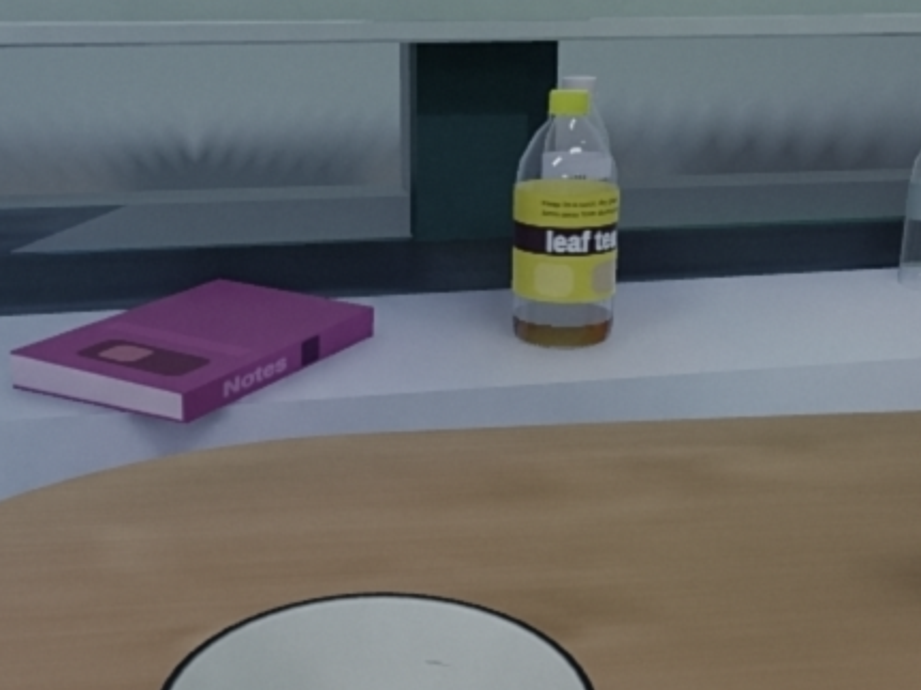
1. How long is the leaf tea bottle @ 573,283 in actual size? Answer in mm. Return JSON.
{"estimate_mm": 203}
2. I'm about to grab the leaf tea bottle @ 573,283. How wide is it? Answer in mm. Return JSON.
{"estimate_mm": 83}
3. how far is the leaf tea bottle @ 573,283 from the magenta rectangular block @ 161,349 in real life
Answer in mm. Return JSON.
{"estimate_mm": 323}
